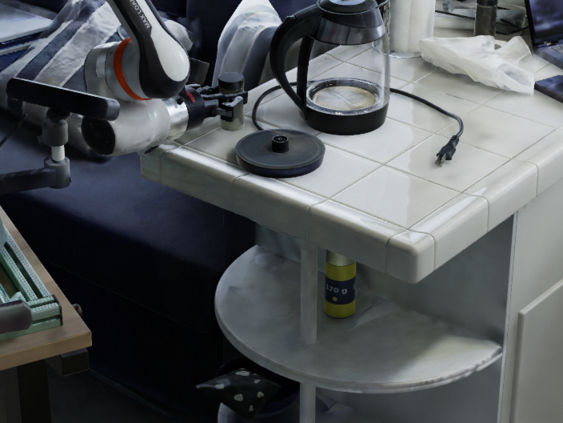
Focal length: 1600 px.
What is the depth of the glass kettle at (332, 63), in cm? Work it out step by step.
Physical size ≈ 20.7 cm
Edges: (270, 63), (390, 63)
Size in pixels = 390 − 270 = 120 px
Depth = focal length × physical size / size in pixels = 1600 × 20.7 / 120 = 276.0 cm
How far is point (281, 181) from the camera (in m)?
2.605
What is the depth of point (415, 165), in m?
2.657
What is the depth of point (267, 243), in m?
3.039
